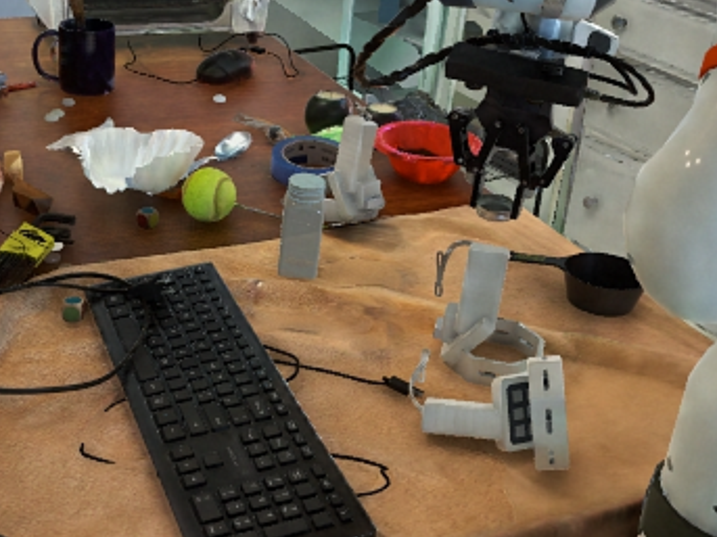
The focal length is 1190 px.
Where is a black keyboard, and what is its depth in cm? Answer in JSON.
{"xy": [260, 498], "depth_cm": 92.6}
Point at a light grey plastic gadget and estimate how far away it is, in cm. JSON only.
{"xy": [354, 180], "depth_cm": 141.7}
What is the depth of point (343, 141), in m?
1.417
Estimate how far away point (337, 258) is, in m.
1.347
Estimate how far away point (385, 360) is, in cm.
115.0
